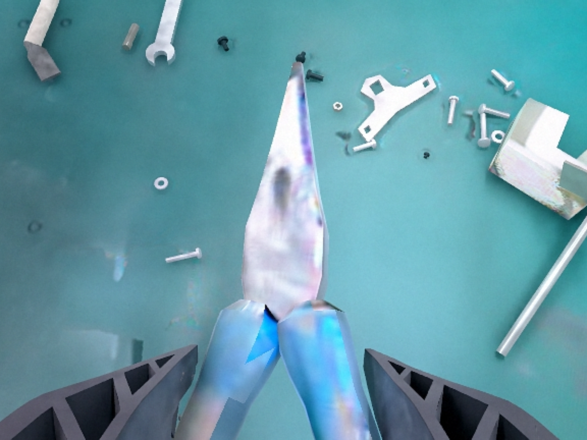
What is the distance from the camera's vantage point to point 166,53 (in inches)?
12.38

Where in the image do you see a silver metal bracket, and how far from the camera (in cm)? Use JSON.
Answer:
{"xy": [383, 102], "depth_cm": 30.2}

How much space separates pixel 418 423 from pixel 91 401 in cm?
5.2

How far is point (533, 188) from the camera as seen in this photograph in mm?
270

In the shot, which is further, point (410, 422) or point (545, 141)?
point (545, 141)

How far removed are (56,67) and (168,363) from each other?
267mm

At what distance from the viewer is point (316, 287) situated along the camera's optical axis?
111 millimetres

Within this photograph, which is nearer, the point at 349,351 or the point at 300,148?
the point at 349,351

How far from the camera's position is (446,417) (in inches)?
3.59

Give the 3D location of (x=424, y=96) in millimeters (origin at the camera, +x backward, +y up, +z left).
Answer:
(-306, 73, -77)

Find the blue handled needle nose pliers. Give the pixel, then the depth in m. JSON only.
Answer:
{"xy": [286, 195], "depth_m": 0.121}

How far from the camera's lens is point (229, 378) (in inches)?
4.11

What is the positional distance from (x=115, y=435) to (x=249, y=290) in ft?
0.156

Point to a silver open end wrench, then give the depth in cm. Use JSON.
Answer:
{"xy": [171, 8], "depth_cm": 33.1}

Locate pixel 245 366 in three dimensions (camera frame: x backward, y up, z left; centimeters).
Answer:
(-10.5, -2.9, 1.0)

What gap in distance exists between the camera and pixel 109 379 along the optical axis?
0.295 ft

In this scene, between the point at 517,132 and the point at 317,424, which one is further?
the point at 517,132

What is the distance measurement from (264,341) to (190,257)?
0.521ft

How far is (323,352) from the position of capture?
10.2 centimetres

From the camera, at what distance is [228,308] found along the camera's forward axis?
0.363 feet

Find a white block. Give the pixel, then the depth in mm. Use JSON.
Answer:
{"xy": [539, 133], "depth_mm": 262}
